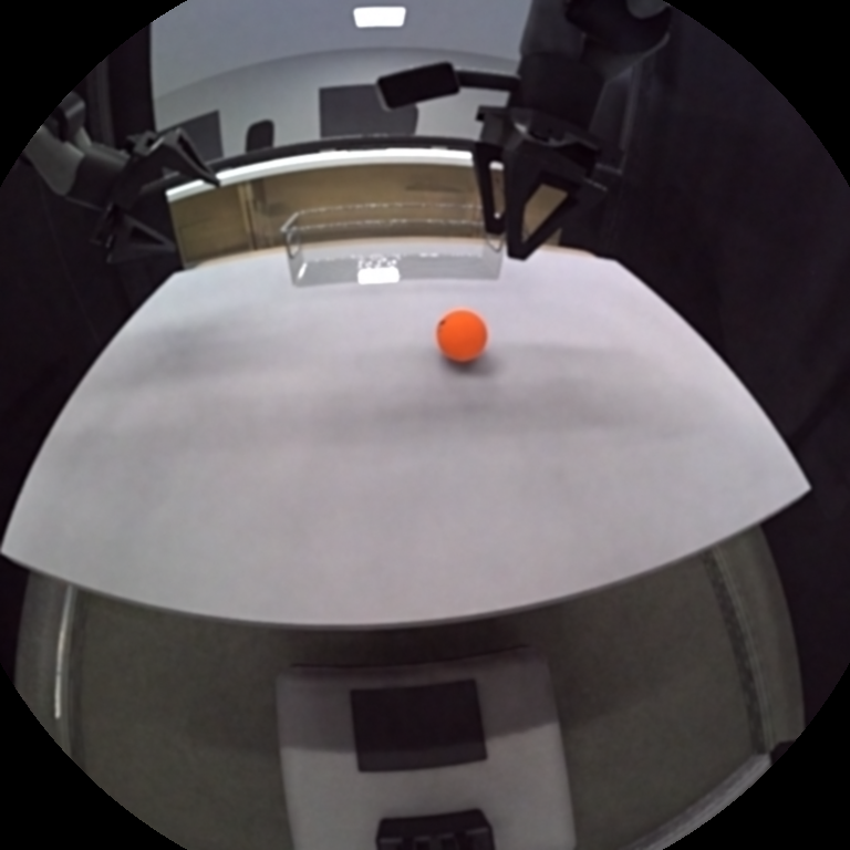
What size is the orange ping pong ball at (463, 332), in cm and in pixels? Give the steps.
Real span ≈ 3.9 cm
Edges: (443, 352), (480, 316)
Span in pixels = √((480 − 443)² + (352 − 316)²) = 52 px
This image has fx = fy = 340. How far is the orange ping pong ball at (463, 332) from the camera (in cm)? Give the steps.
Distance = focal length × real span / span in pixels = 340 × 3.9 / 52 = 25.5 cm
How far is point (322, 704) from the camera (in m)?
0.382
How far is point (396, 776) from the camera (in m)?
0.306
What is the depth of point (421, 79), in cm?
10.7
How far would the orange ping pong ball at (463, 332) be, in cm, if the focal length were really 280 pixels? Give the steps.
Distance = focal length × real span / span in pixels = 280 × 3.9 / 52 = 21.0 cm
